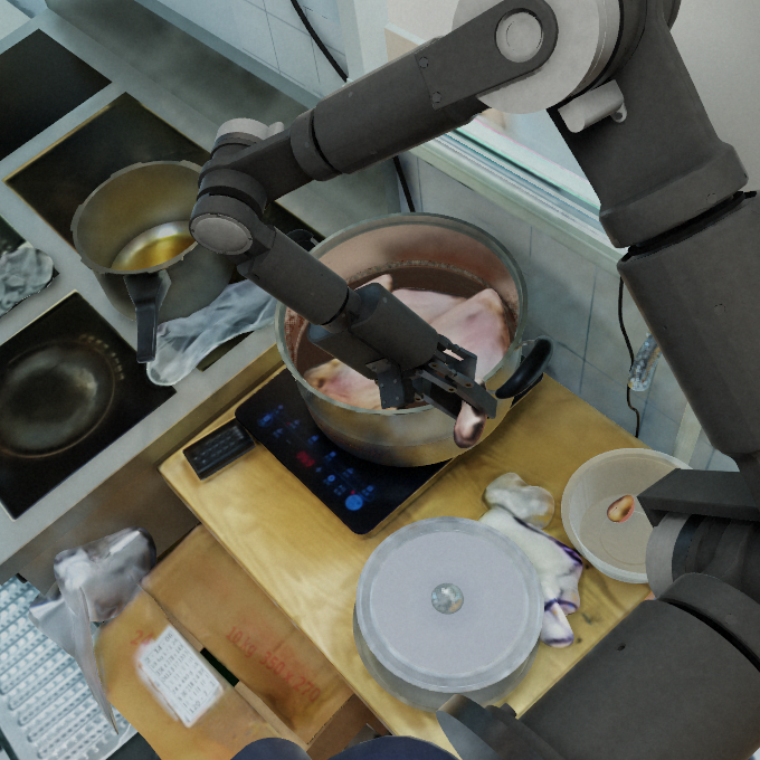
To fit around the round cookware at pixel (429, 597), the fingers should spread 0.2 metres.
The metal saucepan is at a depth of 1.5 metres.
